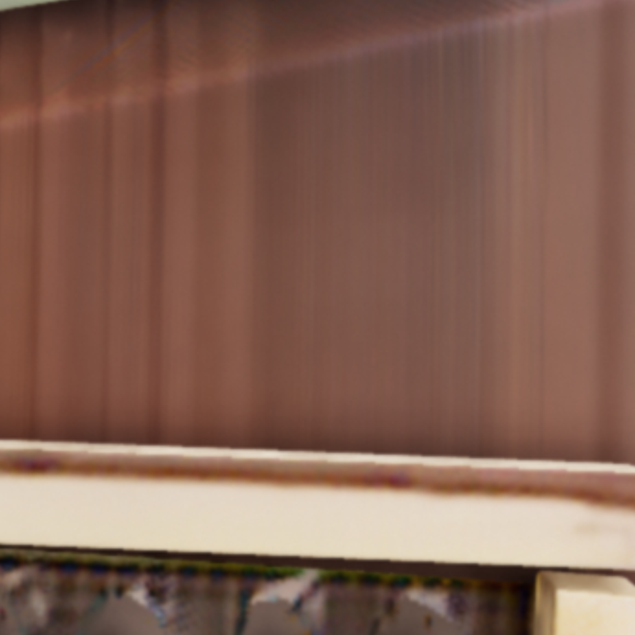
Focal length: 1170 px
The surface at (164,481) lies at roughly 8.8 inches from the camera.
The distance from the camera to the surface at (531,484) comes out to 8.7 inches.
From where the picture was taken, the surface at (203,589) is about 9.6 inches away.
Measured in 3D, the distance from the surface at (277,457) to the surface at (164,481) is 0.9 inches.
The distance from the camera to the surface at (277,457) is 8.8 inches.
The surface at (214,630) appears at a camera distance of 9.6 inches.
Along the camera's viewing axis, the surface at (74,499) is 8.9 inches out.
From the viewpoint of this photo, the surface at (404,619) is 9.5 inches away.
